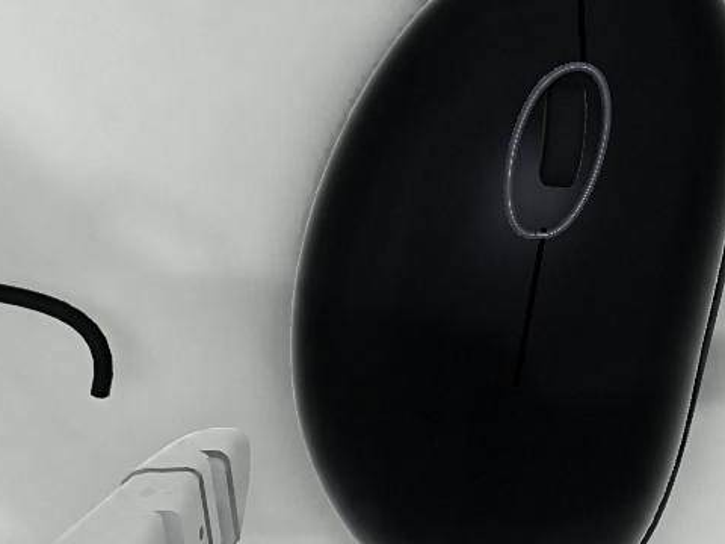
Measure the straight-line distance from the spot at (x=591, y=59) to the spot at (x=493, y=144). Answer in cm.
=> 1.7 centimetres
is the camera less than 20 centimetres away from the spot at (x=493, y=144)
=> yes
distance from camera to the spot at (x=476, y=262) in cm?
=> 11.0 centimetres
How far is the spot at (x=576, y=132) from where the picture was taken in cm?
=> 10.3 centimetres
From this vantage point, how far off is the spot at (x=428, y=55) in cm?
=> 10.9 centimetres
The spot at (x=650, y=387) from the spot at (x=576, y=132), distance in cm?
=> 4.1 centimetres
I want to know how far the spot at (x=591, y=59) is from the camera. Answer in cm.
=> 10.5 centimetres
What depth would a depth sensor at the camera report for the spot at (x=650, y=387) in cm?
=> 11.7 centimetres
